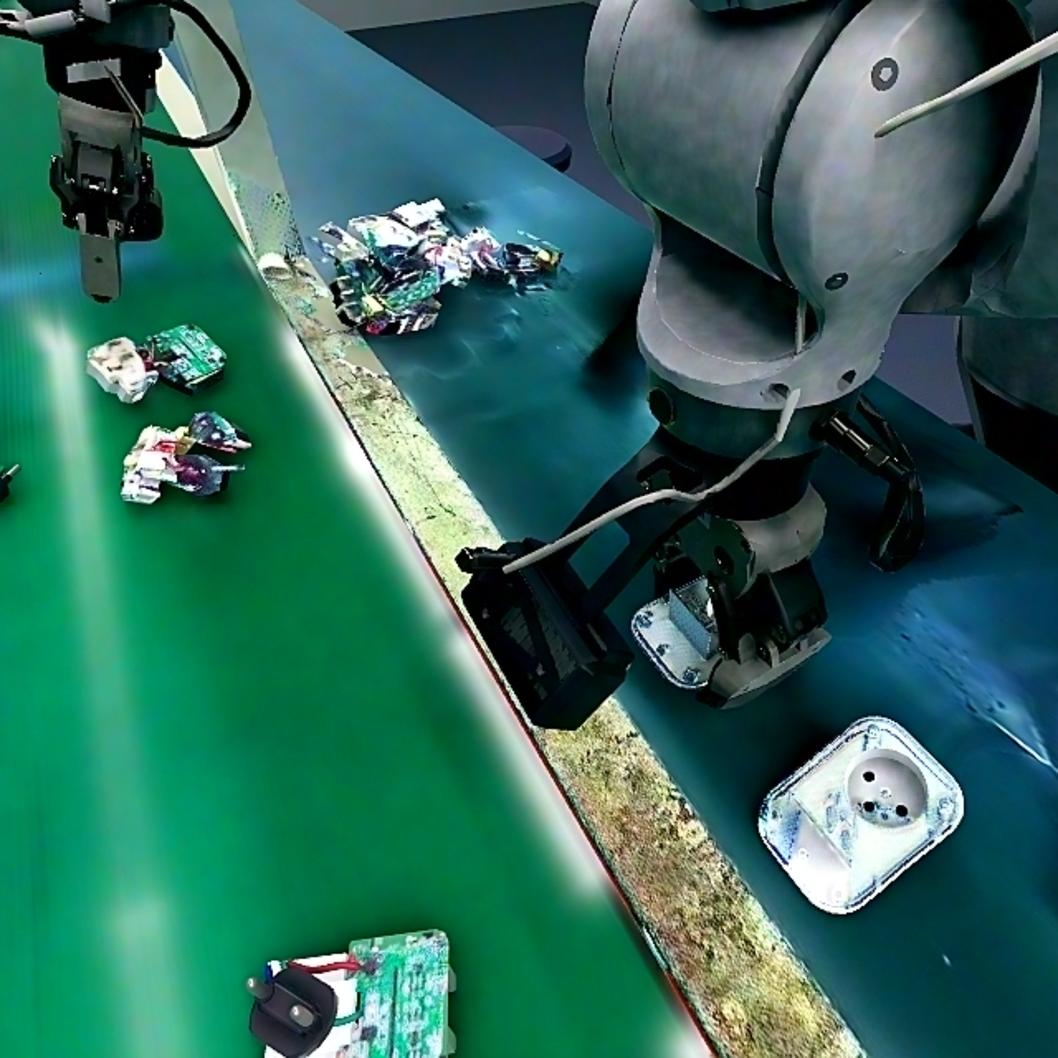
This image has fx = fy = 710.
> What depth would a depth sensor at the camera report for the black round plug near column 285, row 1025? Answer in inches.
9.5
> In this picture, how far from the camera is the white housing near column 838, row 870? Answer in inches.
12.0
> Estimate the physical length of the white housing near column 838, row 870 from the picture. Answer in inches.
3.2
